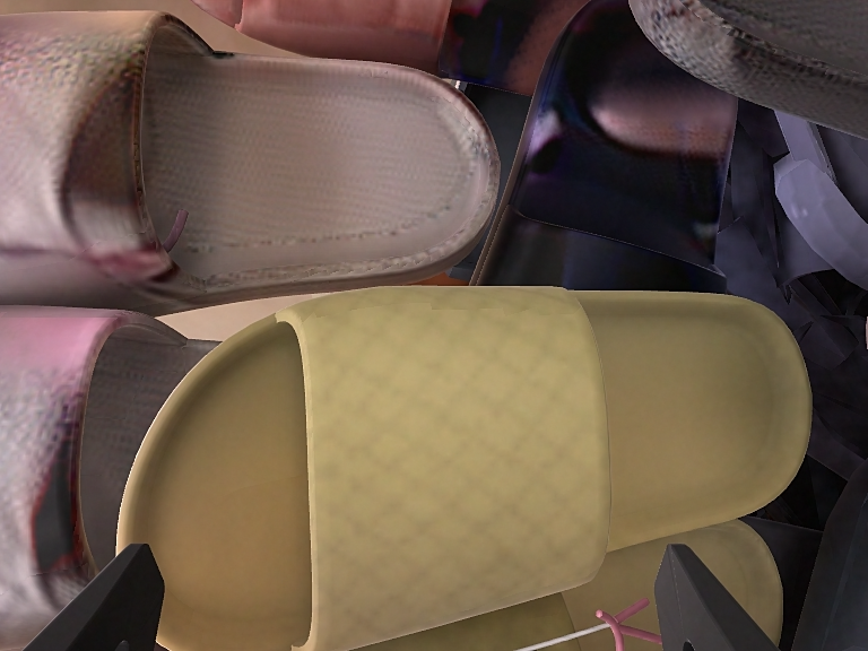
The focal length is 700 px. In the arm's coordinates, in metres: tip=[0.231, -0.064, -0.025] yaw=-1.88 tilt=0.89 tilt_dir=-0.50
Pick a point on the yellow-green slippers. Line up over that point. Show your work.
Yellow-green slippers: at (401, 521)
Where the gripper would land: (368, 536)
Offset right in the image ≈ 0.008 m
Offset up in the image ≈ 0.004 m
Image right, in the arm's axes = (cos(yaw), sin(yaw)) = (cos(-1.88), sin(-1.88)) = (-0.304, -0.953)
Image up, in the arm's axes = (-sin(yaw), cos(yaw)) = (0.953, -0.304)
Move = offset right × image right + offset up × image up = 0.008 × (-0.304, -0.953) + 0.004 × (0.953, -0.304) = (0.001, -0.009) m
Goal = tip + move = (0.231, -0.064) + (0.001, -0.009) = (0.232, -0.073) m
Distance to move = √(0.001² + (-0.009)²) = 0.009 m
Lined up before the move (within 0.02 m)? 0.009 < 0.02, so yes
